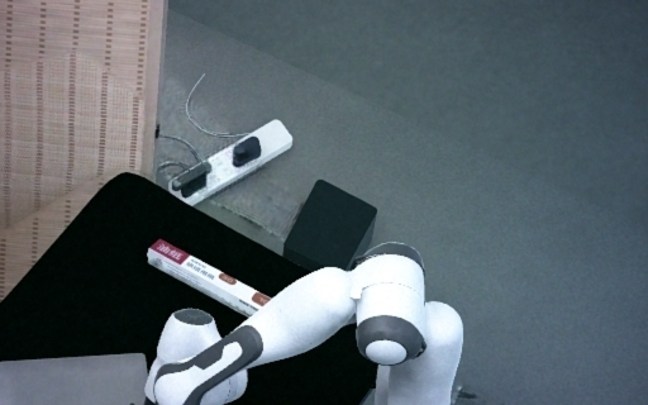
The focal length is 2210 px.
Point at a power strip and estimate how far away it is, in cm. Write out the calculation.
Position in the image: (211, 172)
Edge pixels: (222, 150), (238, 178)
Size in pixels = sqrt((238 - 222)^2 + (178 - 150)^2) = 32 px
Actual size: about 8.6 cm
Distance = focal length * actual size / size in pixels = 2210 * 8.6 / 32 = 593.9 cm
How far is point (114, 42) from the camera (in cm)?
434.5
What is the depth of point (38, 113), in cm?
451.4
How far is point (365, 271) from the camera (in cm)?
364.8
